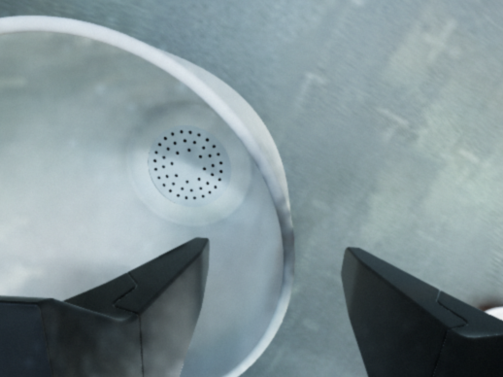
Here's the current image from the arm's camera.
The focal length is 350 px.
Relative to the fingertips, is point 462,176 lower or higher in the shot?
higher
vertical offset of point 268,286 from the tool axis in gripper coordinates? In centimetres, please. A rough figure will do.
down: 2 centimetres
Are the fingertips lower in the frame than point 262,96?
yes
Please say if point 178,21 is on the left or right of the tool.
left
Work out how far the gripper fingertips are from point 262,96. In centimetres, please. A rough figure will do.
around 11 centimetres
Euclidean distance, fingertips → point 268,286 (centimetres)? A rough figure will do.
around 2 centimetres
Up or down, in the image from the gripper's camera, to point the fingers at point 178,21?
up
